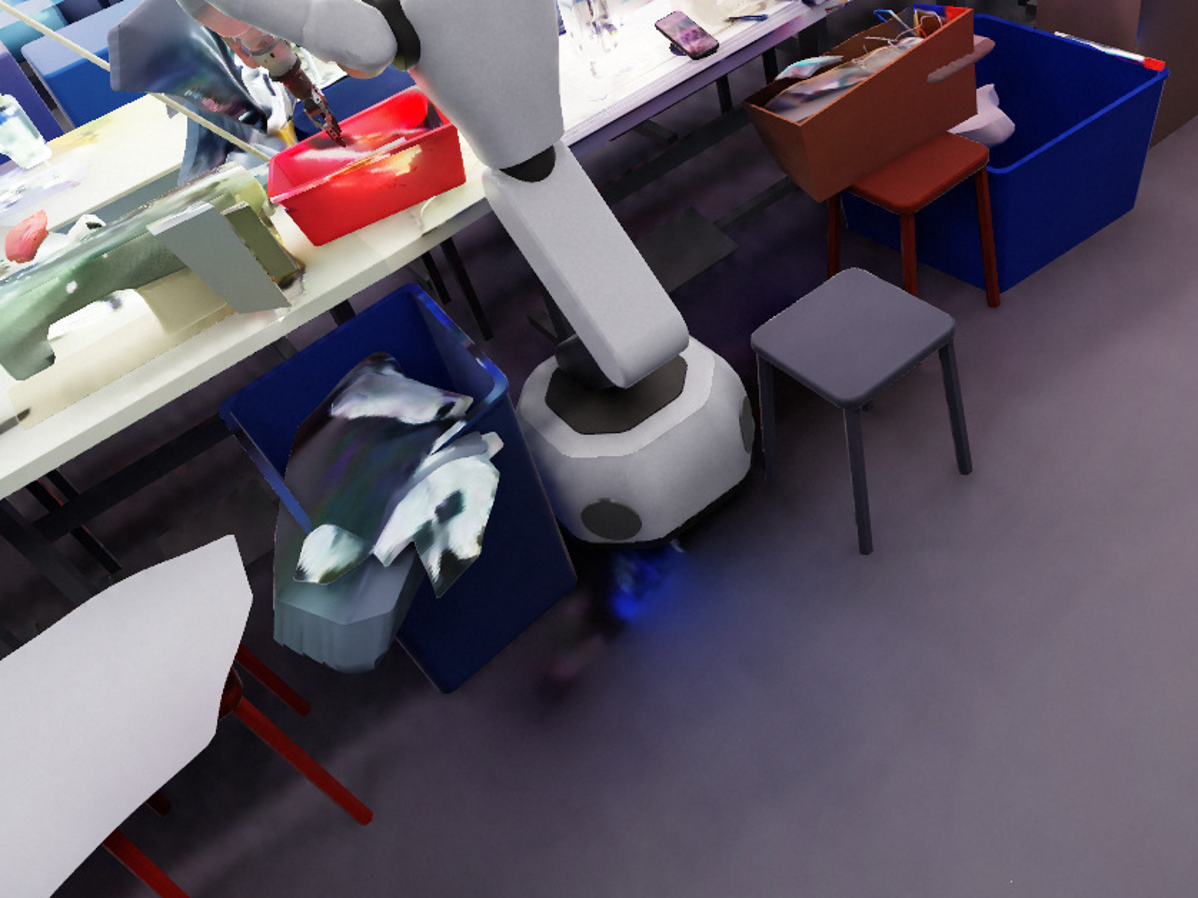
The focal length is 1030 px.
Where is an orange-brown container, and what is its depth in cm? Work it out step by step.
Position in the image: (835, 152)
Edge pixels: (769, 150), (973, 36)
Span in pixels = √((973 - 769)² + (150 - 36)²) = 234 px
Physical span ≈ 53.7 cm
Distance from the camera = focal length × physical span / span in pixels = 1030 × 53.7 / 234 = 236.4 cm
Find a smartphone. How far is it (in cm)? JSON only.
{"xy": [695, 40], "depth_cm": 245.3}
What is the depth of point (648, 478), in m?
2.262
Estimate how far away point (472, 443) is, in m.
1.920
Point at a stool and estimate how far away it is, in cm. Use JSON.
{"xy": [901, 180], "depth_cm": 241.6}
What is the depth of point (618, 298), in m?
2.045
